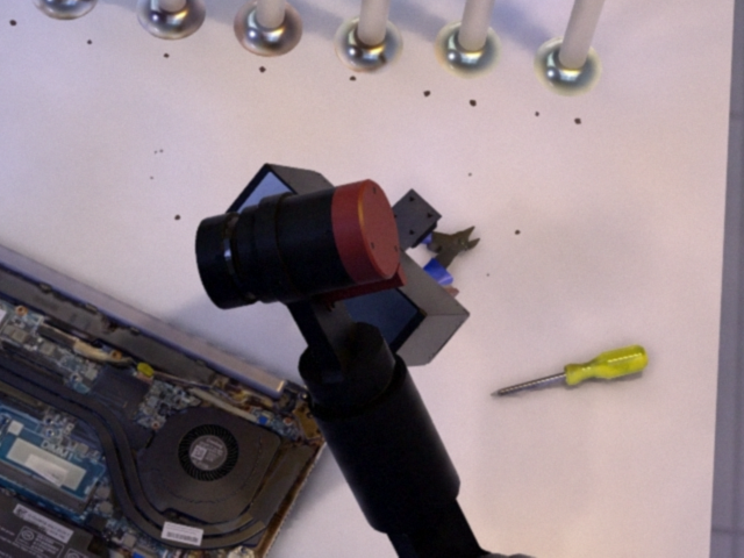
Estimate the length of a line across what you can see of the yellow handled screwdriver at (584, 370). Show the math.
Real span ~ 11.1 cm
Edges: (490, 394), (646, 355)
Span in pixels = sqrt((646 - 490)**2 + (394 - 355)**2) = 161 px
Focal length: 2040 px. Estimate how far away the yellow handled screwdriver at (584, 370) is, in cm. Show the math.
Depth = focal length * real span / span in pixels = 2040 * 11.1 / 161 = 140.6 cm
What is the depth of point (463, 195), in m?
1.484
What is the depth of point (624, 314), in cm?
145.1
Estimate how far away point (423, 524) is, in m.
1.163
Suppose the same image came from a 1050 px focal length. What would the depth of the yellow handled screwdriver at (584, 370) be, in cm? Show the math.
Depth = focal length * real span / span in pixels = 1050 * 11.1 / 161 = 72.4 cm
